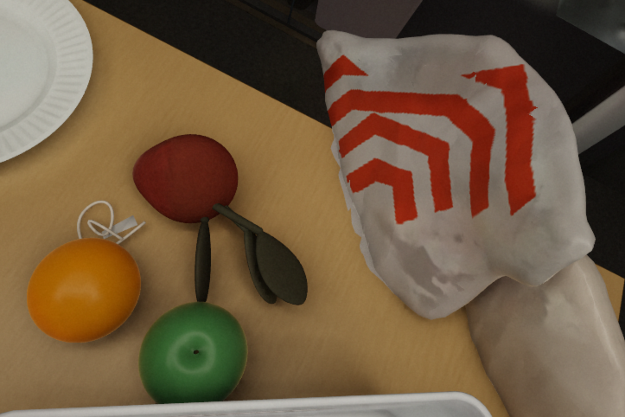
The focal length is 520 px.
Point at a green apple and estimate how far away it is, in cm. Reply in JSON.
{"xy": [190, 365], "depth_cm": 36.1}
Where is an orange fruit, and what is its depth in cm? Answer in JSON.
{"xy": [88, 288], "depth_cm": 37.8}
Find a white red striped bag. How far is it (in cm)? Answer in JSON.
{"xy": [457, 112], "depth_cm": 45.5}
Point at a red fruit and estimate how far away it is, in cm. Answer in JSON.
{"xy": [179, 164], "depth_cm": 42.1}
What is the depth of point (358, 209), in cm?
52.3
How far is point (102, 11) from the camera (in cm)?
53.8
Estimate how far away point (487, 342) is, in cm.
48.1
